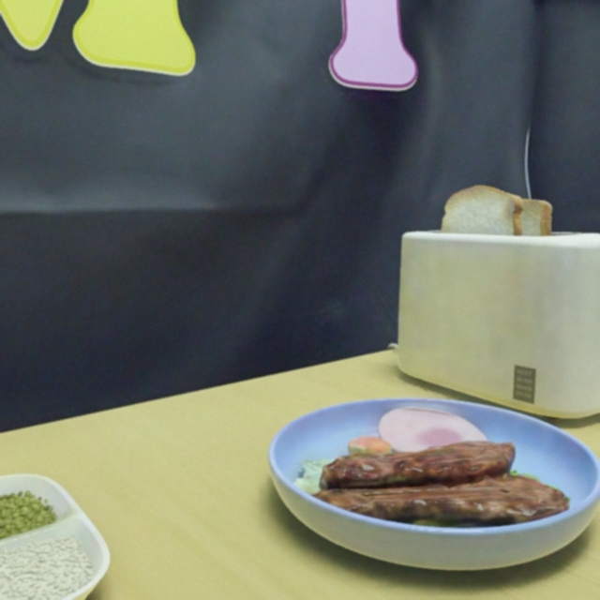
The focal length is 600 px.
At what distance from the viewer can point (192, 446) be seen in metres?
0.494

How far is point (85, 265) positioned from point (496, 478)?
1.586ft

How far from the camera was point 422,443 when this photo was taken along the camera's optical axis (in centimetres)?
45.3

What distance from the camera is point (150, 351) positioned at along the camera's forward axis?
71.4 cm

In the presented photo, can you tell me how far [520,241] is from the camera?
53.3cm

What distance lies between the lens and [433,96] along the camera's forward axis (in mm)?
1020

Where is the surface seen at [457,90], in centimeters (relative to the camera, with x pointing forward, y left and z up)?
(110.6, -28.9, 38.4)

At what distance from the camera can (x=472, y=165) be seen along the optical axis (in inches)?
45.16

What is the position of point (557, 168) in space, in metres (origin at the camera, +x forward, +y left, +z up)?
(1.279, -0.545, 0.279)

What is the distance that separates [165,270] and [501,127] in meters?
0.788

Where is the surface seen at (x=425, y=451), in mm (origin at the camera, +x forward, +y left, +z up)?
(382, -79, -96)

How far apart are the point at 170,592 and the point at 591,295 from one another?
1.319 feet

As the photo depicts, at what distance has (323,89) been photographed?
89.9 centimetres

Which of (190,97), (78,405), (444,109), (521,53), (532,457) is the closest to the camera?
(532,457)

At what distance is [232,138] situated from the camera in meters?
0.794

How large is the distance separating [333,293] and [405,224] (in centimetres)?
22.1

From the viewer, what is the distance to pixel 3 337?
605mm

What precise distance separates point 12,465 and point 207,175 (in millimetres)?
429

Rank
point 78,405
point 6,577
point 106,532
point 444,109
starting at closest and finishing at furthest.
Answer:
point 6,577 → point 106,532 → point 78,405 → point 444,109

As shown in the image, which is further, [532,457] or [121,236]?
[121,236]

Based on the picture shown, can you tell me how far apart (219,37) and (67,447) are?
55.7 centimetres

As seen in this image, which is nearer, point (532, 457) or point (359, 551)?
point (359, 551)

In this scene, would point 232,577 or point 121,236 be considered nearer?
point 232,577
